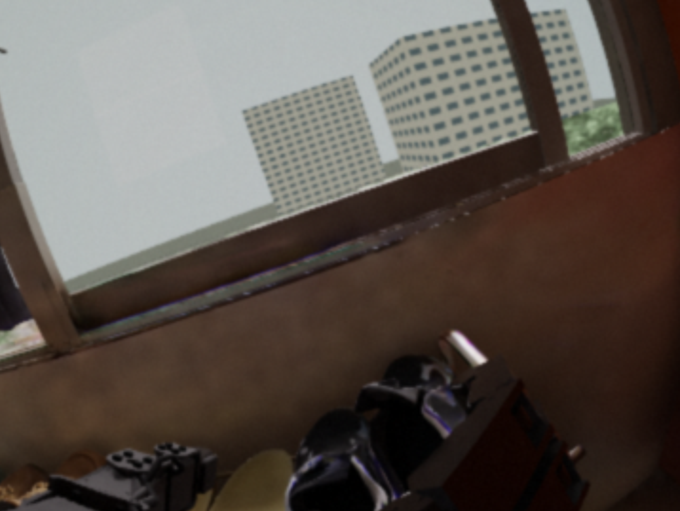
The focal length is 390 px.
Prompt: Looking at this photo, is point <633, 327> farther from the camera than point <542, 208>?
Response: yep

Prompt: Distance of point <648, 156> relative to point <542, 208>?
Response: 26cm

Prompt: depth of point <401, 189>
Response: 48cm

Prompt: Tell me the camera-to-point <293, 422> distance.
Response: 50cm

